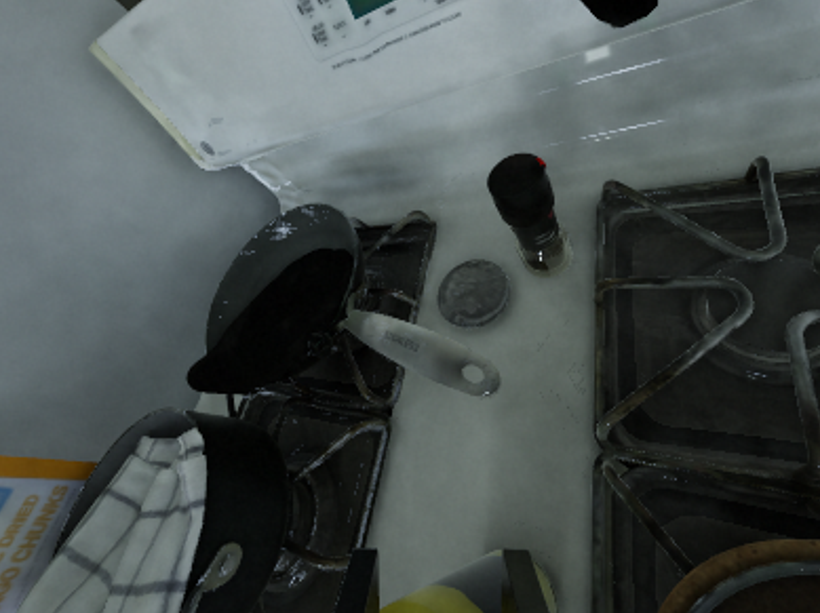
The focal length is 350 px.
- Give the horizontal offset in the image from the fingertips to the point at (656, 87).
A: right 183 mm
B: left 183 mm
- A
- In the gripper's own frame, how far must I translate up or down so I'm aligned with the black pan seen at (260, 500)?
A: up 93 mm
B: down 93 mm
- B
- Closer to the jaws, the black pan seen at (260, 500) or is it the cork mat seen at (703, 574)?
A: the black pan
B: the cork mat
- B
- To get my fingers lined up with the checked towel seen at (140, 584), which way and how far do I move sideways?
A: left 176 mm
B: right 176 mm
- A
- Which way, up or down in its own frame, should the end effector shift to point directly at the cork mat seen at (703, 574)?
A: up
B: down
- B
